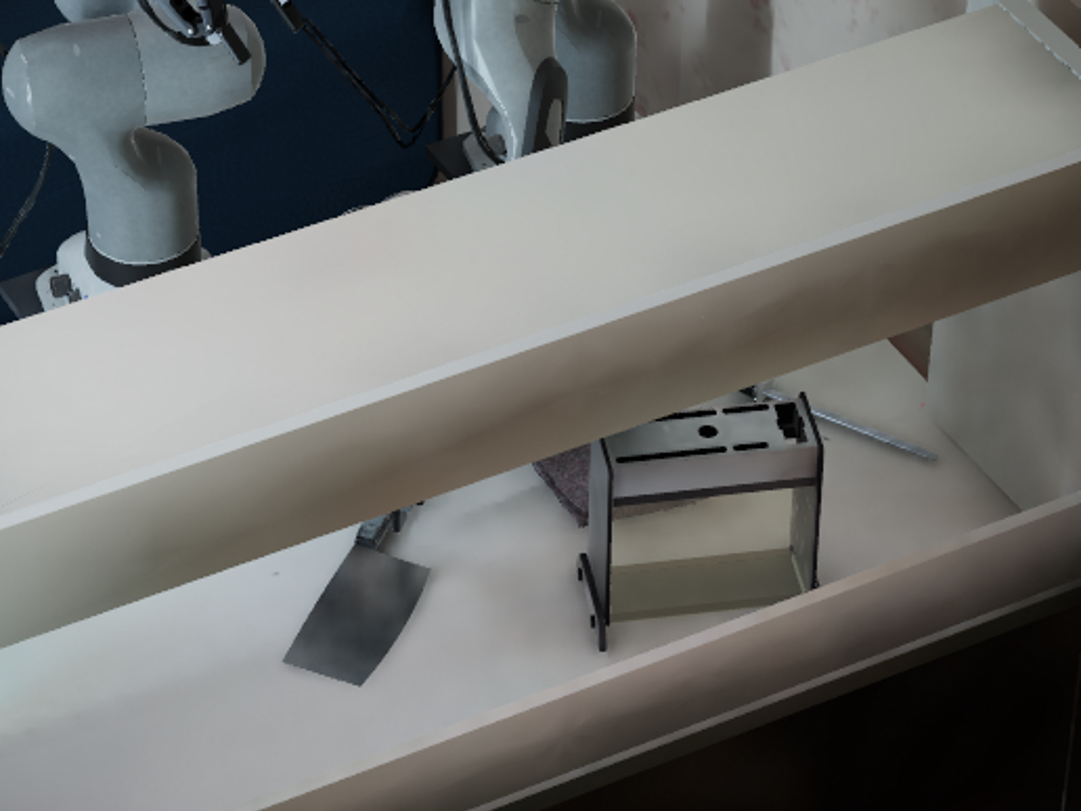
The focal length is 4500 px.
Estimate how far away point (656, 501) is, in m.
4.175
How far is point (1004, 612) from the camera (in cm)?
429.4
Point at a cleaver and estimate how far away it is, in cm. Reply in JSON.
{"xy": [371, 621], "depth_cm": 428.6}
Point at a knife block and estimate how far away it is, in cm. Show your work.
Pixel: (677, 514)
Edges: (588, 546), (823, 482)
Span in the image = sqrt((823 - 588)**2 + (546 - 482)**2) = 244 px
True span ~ 23.4 cm
Depth = focal length * true span / span in the image = 4500 * 23.4 / 244 = 431.6 cm
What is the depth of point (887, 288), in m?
3.933
